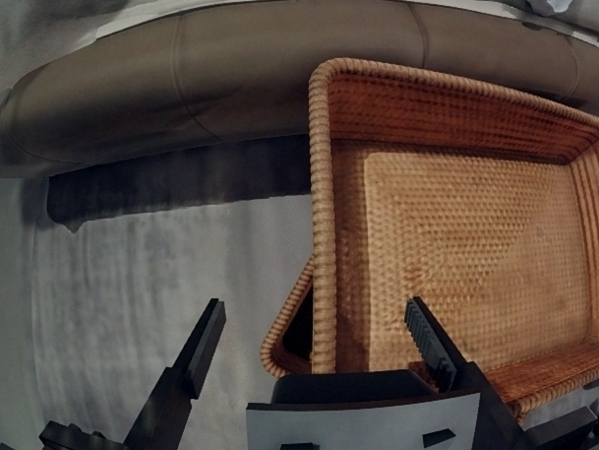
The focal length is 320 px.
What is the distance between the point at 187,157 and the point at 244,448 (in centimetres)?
46.3

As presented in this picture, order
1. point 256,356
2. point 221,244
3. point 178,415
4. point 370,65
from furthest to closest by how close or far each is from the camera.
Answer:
point 221,244 → point 256,356 → point 370,65 → point 178,415

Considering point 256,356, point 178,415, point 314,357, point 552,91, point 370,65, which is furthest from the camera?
point 256,356

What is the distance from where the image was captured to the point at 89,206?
482 millimetres

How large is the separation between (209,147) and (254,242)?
17.7 centimetres

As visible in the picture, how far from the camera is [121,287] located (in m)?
0.448

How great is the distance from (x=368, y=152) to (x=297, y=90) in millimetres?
112

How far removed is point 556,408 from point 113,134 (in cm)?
79.4

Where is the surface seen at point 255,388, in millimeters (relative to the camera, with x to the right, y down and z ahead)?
(-62, 230, 412)

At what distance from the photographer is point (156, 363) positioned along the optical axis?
420mm

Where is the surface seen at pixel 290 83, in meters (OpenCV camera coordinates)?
(-0.008, -0.130, 0.276)

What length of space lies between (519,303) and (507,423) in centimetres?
31.0

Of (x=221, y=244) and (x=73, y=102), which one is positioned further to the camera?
(x=221, y=244)

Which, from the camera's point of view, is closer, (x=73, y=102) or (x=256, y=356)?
(x=73, y=102)

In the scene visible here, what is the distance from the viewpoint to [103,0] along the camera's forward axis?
24.0 centimetres

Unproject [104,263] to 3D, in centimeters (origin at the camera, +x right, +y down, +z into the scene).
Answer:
(-31.7, 6.3, 45.7)

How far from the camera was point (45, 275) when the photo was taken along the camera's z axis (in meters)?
0.452

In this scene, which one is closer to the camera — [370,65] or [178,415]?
[178,415]

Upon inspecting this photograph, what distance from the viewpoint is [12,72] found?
251 mm

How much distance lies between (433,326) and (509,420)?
0.059 m

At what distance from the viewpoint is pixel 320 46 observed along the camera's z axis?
251 mm

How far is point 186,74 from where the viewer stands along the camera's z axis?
25.6cm

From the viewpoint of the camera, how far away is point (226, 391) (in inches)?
16.18
